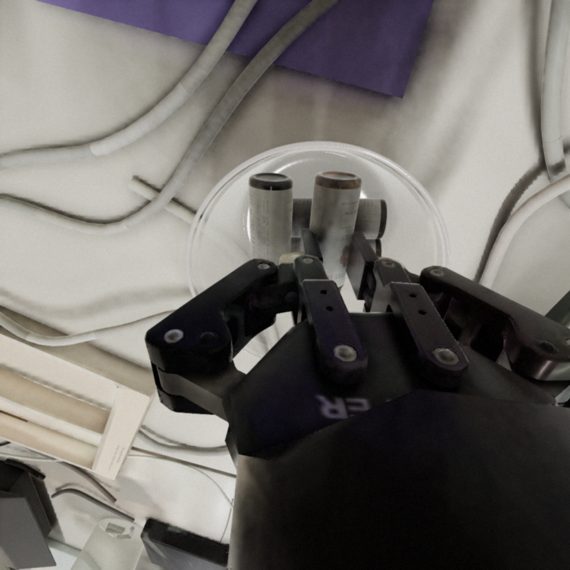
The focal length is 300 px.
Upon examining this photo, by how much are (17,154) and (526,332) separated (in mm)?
282

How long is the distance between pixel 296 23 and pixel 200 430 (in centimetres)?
36.7

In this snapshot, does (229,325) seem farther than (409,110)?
No

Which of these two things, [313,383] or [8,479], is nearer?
[313,383]

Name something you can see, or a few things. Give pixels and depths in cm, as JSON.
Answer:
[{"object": "grey cable", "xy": [204, 141], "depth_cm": 16.3}, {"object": "purple sheet", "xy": [346, 35], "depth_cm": 14.1}]

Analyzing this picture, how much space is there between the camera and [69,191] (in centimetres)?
21.0

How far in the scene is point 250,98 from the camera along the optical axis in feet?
0.549

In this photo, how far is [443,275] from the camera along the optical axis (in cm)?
12.0

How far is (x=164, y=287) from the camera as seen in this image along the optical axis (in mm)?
243

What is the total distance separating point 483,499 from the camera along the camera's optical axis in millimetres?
32

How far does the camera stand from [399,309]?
94 millimetres

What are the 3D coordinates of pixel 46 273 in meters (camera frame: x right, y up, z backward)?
(-0.199, 0.010, -0.250)

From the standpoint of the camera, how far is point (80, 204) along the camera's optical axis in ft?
0.700

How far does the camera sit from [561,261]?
0.638ft

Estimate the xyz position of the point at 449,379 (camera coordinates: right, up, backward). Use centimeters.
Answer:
(3.9, -2.3, -7.2)

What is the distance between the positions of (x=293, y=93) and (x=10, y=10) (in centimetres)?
15.6

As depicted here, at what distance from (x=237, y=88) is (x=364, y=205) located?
0.089m

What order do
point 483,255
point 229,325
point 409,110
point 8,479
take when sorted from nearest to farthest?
1. point 229,325
2. point 409,110
3. point 483,255
4. point 8,479
